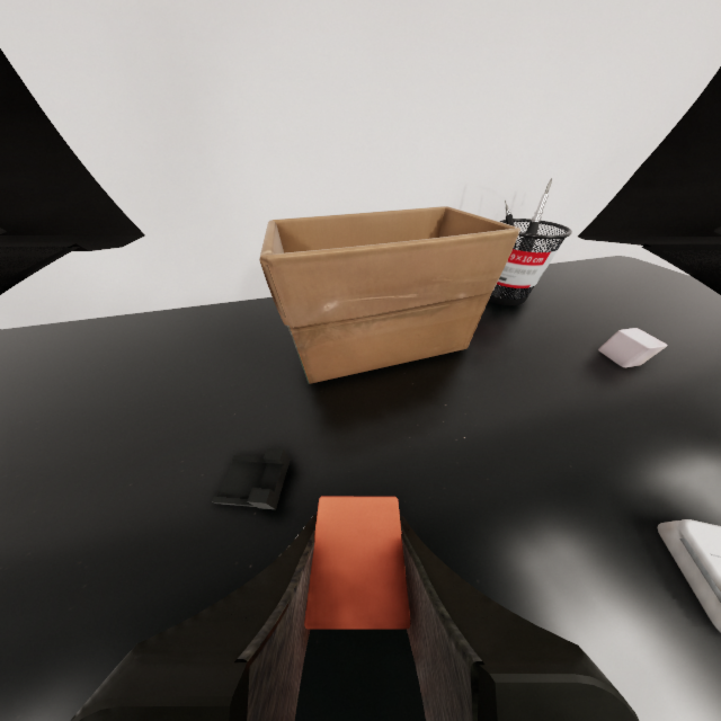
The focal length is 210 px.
lens-to-orange block located at (354, 575) distance - 72 millimeters
the brown box located at (334, 266) / the white block located at (624, 353) distance - 336 millimeters
the point at (188, 400)–the orange block located at (354, 575) distance - 228 millimeters
dist the black mesh pen holder located at (521, 263) to the point at (34, 71) - 550 millimeters
the white block located at (624, 353) depth value - 237 millimeters
the black mesh pen holder located at (521, 263) behind the point at (367, 563) (depth) - 217 millimeters
